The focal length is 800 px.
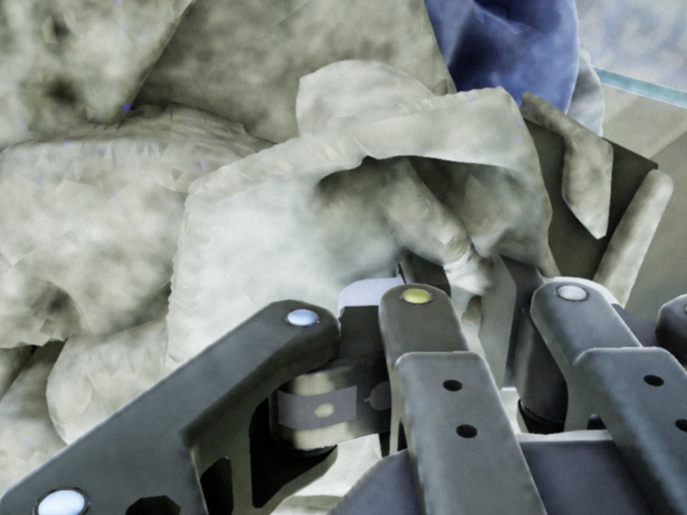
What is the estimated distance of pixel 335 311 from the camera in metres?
0.154

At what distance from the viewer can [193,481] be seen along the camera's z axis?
89 mm

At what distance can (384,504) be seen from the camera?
0.090 m

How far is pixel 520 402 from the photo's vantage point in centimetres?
14.1

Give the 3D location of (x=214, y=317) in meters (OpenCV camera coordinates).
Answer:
(-0.024, 0.011, 0.151)

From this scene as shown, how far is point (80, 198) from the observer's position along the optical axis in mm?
178

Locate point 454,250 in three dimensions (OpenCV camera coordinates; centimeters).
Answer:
(2.0, -0.1, 14.1)

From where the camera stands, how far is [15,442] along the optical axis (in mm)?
203

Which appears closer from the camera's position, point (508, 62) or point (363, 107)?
point (363, 107)

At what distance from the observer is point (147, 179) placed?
0.178 meters

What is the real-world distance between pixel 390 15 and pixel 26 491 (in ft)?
0.566

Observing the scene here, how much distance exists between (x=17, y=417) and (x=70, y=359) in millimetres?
27

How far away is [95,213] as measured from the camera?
180mm

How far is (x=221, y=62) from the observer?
0.222m

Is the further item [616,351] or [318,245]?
[318,245]

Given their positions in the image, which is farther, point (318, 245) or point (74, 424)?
point (74, 424)

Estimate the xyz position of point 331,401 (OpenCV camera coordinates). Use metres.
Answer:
(-0.002, 0.022, 0.123)

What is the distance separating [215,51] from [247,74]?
0.011 meters

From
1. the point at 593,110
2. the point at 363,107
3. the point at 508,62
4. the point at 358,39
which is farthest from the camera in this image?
the point at 593,110

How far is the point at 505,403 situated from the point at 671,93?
0.263 m

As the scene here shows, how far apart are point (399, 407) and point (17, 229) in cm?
11.9

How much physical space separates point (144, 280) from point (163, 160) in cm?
3.0

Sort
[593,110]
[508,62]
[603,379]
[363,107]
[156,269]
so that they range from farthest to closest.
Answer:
[593,110], [508,62], [156,269], [363,107], [603,379]
